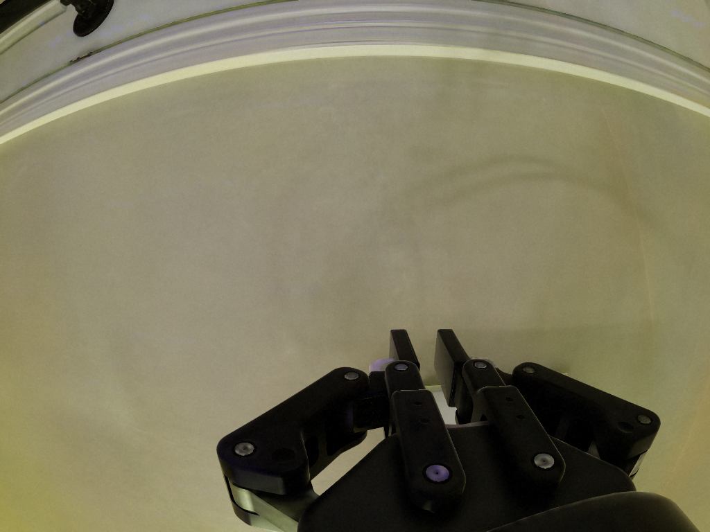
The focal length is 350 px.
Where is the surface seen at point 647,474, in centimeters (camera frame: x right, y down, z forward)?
(32.4, 23.1, 23.5)

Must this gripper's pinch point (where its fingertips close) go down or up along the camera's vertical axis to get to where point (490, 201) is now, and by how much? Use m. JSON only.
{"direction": "up", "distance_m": 0.087}

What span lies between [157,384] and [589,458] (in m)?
0.307

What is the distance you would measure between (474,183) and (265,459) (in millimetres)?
224

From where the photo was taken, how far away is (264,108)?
243mm

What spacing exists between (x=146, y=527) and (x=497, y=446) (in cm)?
42.4

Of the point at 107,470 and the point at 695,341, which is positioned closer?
the point at 695,341

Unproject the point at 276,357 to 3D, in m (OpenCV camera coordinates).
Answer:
(-0.059, 0.069, 0.250)

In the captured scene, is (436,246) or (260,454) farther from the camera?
(436,246)

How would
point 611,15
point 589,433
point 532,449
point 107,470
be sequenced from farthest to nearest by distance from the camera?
1. point 107,470
2. point 611,15
3. point 589,433
4. point 532,449

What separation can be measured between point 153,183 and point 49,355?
23.4cm

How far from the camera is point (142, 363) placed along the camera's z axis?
25.7 cm

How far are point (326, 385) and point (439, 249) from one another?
0.159 meters

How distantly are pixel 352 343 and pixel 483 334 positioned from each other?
97mm

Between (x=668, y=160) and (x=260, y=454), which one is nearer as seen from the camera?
(x=260, y=454)

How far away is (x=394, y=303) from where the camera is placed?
0.799 ft

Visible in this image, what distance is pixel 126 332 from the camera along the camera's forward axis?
0.257 meters

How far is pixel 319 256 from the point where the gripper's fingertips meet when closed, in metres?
0.109

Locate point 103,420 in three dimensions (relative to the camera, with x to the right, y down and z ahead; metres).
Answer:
(-0.256, 0.157, 0.264)

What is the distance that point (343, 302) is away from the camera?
0.245 metres

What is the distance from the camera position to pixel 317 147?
242 mm

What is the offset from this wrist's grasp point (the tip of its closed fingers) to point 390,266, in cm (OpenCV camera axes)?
(-0.7, -4.0, 7.8)

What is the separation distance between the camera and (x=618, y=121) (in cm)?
22.6

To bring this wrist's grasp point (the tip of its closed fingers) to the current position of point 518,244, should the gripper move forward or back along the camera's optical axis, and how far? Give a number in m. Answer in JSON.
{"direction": "forward", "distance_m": 0.072}

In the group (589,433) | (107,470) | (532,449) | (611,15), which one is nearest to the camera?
(532,449)

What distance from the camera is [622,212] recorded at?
0.754ft

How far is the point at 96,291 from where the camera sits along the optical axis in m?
0.258
